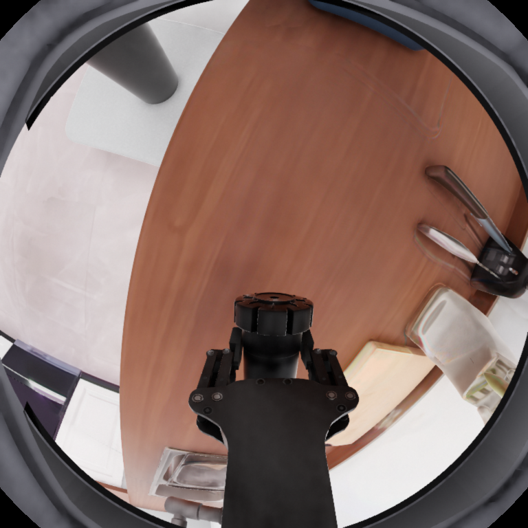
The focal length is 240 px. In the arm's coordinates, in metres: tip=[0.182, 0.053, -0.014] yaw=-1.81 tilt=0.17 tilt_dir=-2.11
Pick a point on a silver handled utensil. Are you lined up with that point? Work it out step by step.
Silver handled utensil: pixel (430, 231)
Going straight down, the gripper lands at: (268, 329)
Gap right in the image ≈ 0.208 m
Gap up in the image ≈ 0.069 m
Image right, in the arm's axes = (cos(yaw), sin(yaw)) = (cos(-1.81), sin(-1.81)) = (-0.237, -0.972)
Image up, in the arm's axes = (-sin(yaw), cos(yaw)) = (0.972, -0.237)
Move = gap right * image right + gap up * image up = 0.208 * (-0.237, -0.972) + 0.069 * (0.972, -0.237) = (0.018, -0.219) m
New position = tip + move = (0.182, 0.053) + (0.018, -0.219) = (0.200, -0.166) m
Length of the move = sqrt(0.018^2 + (-0.219)^2) = 0.220 m
Lined up (within 0.02 m)? 0.220 >= 0.02, so no
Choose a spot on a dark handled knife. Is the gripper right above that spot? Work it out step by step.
Dark handled knife: pixel (441, 173)
Going straight down, the gripper lands at: (268, 329)
Gap right in the image ≈ 0.206 m
Gap up in the image ≈ 0.142 m
Image right, in the arm's axes = (cos(yaw), sin(yaw)) = (cos(-1.81), sin(-1.81)) = (-0.237, -0.972)
Image up, in the arm's axes = (-sin(yaw), cos(yaw)) = (0.972, -0.237)
Move = gap right * image right + gap up * image up = 0.206 * (-0.237, -0.972) + 0.142 * (0.972, -0.237) = (0.089, -0.234) m
New position = tip + move = (0.182, 0.053) + (0.089, -0.234) = (0.271, -0.181) m
Length of the move = sqrt(0.089^2 + (-0.234)^2) = 0.250 m
Lined up (within 0.02 m)? 0.250 >= 0.02, so no
